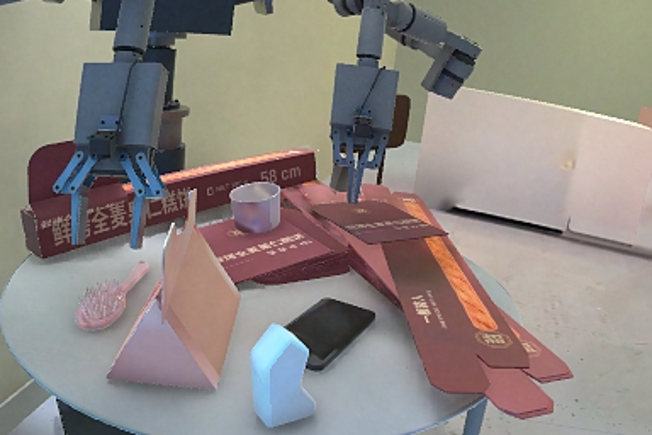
**Question:** In this image, is the light blue angular block narrower than 100 mm? Write 1 for yes and 0 for no.
**Answer:** 1

**Question:** How far is the pink hairbrush seen at (89, 318) to the long maroon packaging seen at (449, 361)? Reply in plain English.
**Answer:** It's about 378 mm.

